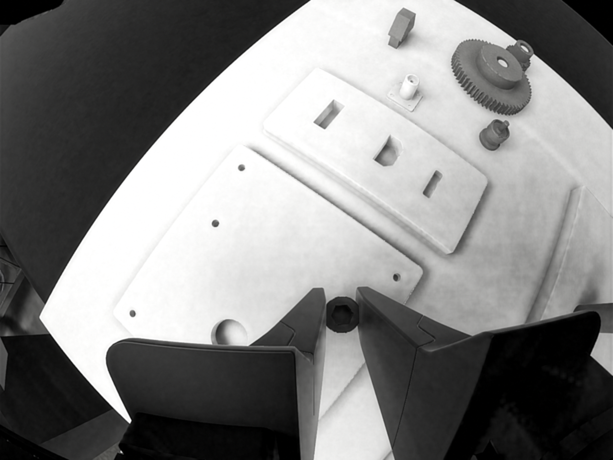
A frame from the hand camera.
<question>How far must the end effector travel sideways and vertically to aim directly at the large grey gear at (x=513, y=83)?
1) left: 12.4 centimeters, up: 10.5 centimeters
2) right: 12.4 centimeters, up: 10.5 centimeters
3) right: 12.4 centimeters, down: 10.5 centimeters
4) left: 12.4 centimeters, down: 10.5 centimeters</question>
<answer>2</answer>
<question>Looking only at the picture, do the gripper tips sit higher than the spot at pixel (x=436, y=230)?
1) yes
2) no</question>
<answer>2</answer>
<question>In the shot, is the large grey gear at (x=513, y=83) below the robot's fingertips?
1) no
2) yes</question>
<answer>1</answer>
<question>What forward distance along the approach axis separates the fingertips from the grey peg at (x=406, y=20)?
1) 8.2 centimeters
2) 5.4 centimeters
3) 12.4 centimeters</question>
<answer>1</answer>
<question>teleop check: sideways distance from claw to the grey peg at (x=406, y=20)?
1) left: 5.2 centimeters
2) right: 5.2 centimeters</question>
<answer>2</answer>
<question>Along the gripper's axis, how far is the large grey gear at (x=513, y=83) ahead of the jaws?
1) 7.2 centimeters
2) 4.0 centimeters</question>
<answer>1</answer>
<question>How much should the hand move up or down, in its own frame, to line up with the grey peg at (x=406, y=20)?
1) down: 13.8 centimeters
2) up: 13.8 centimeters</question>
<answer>2</answer>
